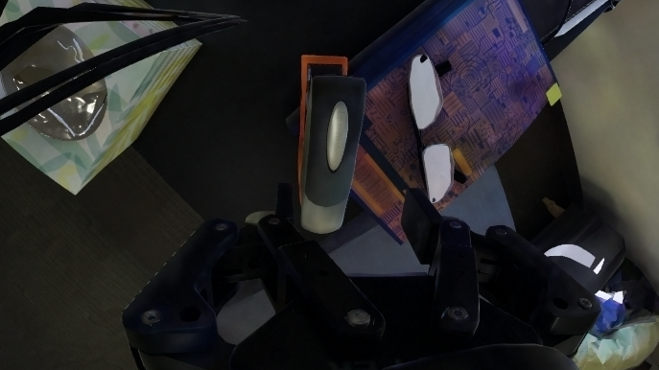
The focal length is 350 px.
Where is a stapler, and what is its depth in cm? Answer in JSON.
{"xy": [321, 156], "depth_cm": 20.7}
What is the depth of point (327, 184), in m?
0.218
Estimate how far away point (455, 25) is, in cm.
25.2
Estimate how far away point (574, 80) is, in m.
0.839
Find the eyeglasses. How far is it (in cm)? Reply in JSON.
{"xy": [432, 162], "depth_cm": 27.7}
